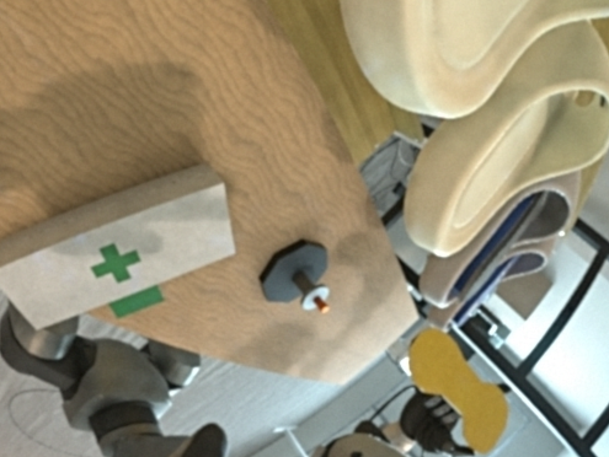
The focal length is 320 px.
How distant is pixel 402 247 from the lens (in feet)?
4.691

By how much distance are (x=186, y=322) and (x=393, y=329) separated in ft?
1.607

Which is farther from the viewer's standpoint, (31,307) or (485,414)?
(485,414)

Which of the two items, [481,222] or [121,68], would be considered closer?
[121,68]

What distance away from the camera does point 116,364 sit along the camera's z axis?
31.5cm

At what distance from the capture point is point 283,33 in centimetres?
16.9

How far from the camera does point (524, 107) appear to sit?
0.445 ft

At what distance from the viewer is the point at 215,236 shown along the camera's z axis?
0.192 metres

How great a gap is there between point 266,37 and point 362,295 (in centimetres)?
35.6

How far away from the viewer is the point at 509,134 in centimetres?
15.5

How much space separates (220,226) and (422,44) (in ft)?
0.494

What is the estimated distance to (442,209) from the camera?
0.146 metres

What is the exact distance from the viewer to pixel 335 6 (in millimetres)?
456

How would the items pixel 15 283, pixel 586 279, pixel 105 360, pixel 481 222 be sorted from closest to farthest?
pixel 15 283, pixel 481 222, pixel 105 360, pixel 586 279

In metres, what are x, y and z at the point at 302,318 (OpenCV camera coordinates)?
(-0.002, 0.110, 0.379)

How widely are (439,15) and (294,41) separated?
0.454 m

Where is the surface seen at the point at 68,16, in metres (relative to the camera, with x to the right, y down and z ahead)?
(-0.109, -0.101, 0.098)
